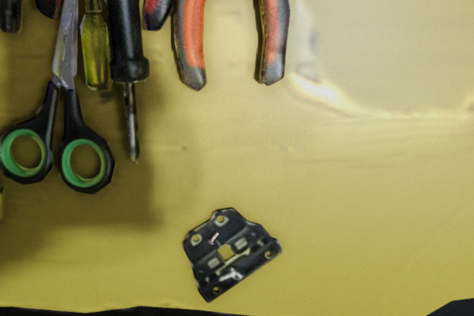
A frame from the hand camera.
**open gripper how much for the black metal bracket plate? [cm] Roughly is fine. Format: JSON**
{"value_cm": 5}

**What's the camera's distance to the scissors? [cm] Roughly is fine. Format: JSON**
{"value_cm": 28}

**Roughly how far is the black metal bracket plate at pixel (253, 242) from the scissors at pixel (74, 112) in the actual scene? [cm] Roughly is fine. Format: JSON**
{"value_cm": 14}

